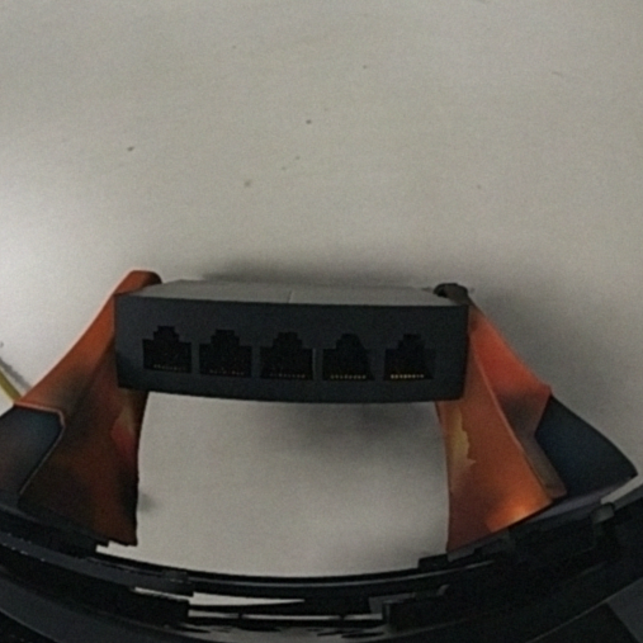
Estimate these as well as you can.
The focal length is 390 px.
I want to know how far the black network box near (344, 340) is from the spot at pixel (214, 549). 13.4cm
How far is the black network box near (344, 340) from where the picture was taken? 10.1cm
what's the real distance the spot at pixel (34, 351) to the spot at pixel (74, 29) 14.6cm
